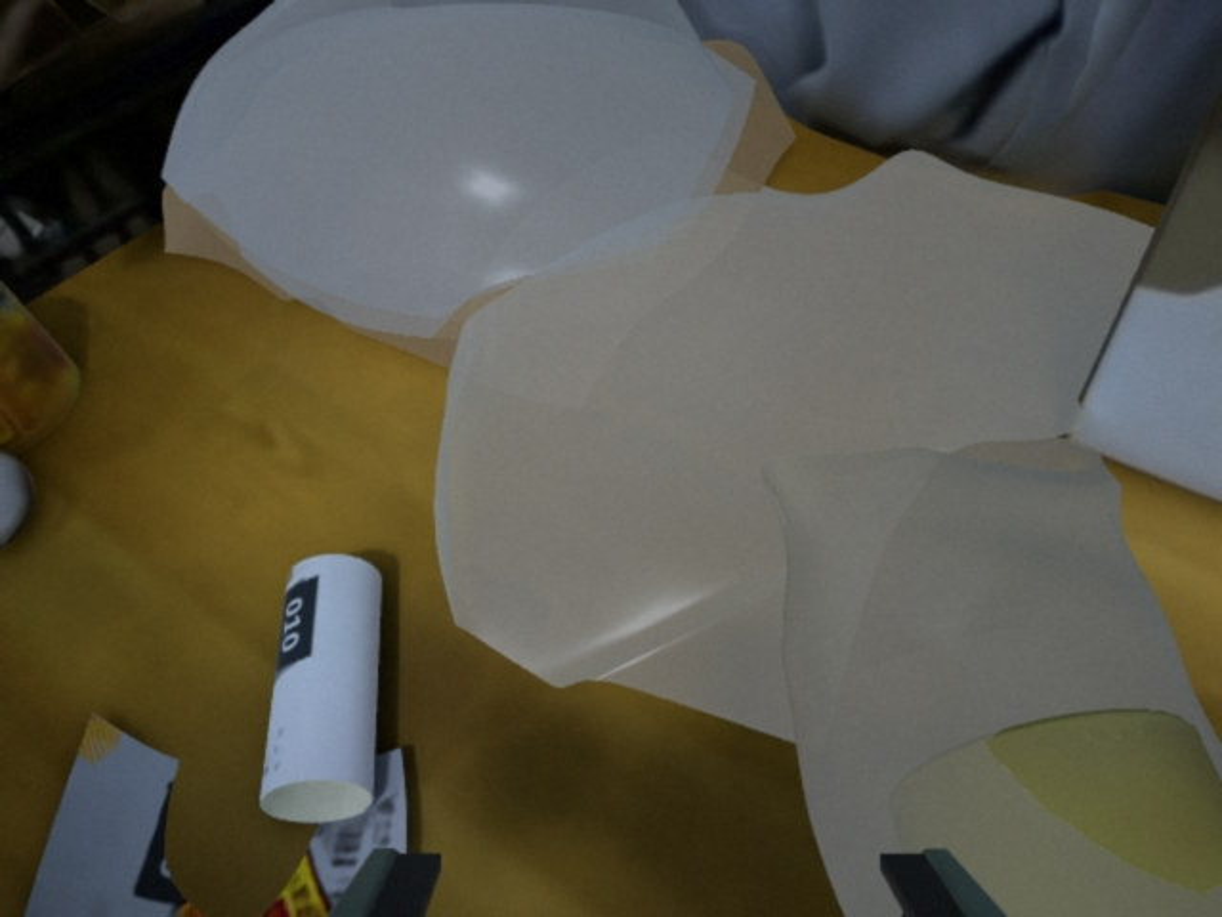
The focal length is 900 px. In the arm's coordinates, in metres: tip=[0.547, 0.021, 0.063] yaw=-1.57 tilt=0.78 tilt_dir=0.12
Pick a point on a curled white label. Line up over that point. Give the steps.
Curled white label: at (316, 711)
Spot straight below the gripper: below the picture
Offset right in the picture: about -0.106 m
Offset up in the picture: about 0.065 m
Picture right, in the arm's axes = (cos(yaw), sin(yaw)) = (cos(-1.57), sin(-1.57)) = (0.001, -1.000)
Picture up, in the arm's axes = (-sin(yaw), cos(yaw)) = (1.000, 0.001)
Move = offset right * picture right + offset up * picture up = -0.106 * (0.001, -1.000) + 0.065 * (1.000, 0.001) = (0.065, 0.106) m
Goal = tip + move = (0.547, 0.021) + (0.065, 0.106) = (0.612, 0.127) m
Distance to move = sqrt(0.065^2 + 0.106^2) = 0.124 m
Lined up before the move (within 0.02 m)? 0.124 >= 0.02, so no
